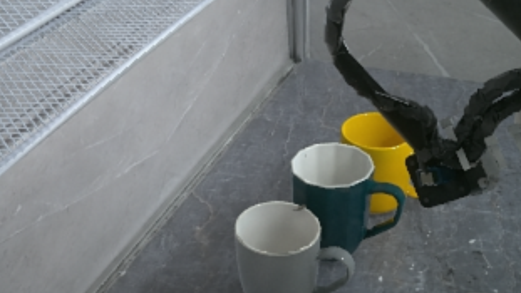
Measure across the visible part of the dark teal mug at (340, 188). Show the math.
Actual size ≈ 11.5 cm
Edges: (311, 145), (372, 235)
Size in the image = √((372 − 311)² + (235 − 145)²) = 109 px
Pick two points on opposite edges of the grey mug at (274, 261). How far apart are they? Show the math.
Actual size ≈ 9.6 cm
Edges: (241, 285), (319, 230)
Size in the image = √((319 − 241)² + (285 − 230)²) = 95 px
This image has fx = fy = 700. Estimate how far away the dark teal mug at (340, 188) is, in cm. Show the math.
Depth = focal length × actual size / size in the image = 700 × 11.5 / 109 = 73.9 cm
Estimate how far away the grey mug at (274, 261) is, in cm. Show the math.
Depth = focal length × actual size / size in the image = 700 × 9.6 / 95 = 70.7 cm
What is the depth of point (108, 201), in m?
0.80
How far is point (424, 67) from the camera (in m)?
1.19
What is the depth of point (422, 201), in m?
0.40
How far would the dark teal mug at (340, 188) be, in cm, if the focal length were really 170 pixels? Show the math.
Depth = focal length × actual size / size in the image = 170 × 11.5 / 109 = 17.9 cm
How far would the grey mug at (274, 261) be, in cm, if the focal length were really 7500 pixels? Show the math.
Depth = focal length × actual size / size in the image = 7500 × 9.6 / 95 = 757.9 cm
